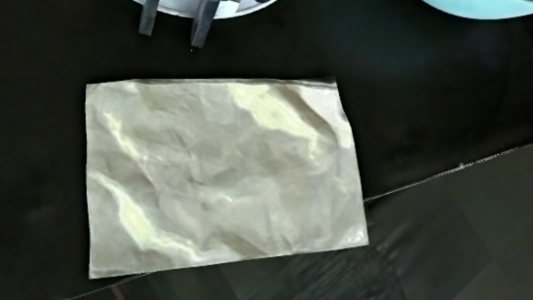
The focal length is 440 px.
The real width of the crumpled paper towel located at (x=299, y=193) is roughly 11 centimetres.
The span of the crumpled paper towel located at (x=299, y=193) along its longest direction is 16 centimetres.
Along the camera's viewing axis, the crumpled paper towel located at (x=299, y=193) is 27 centimetres out.
